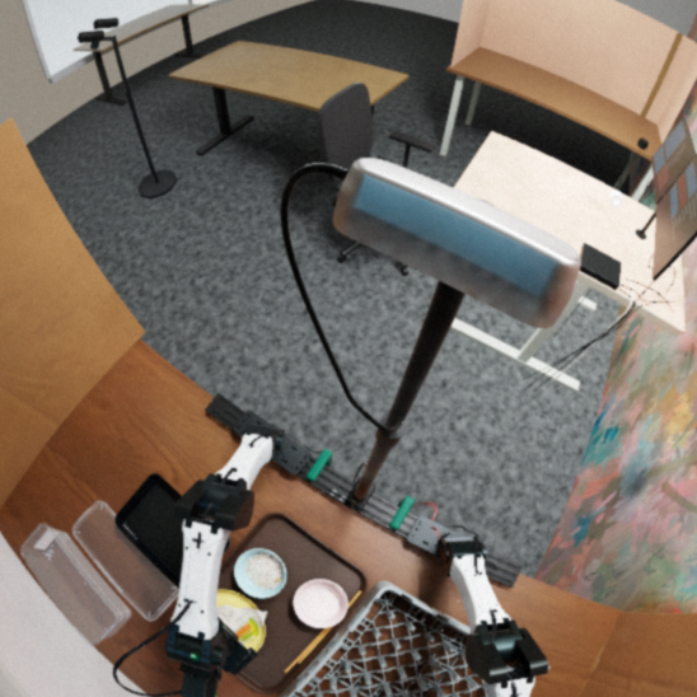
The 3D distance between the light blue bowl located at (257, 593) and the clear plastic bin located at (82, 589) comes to 0.491 m.
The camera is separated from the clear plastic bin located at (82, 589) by 0.756 m.
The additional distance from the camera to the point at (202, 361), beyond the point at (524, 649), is 1.481 m.
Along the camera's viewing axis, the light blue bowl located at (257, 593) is 0.789 m out.
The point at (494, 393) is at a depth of 1.887 m.
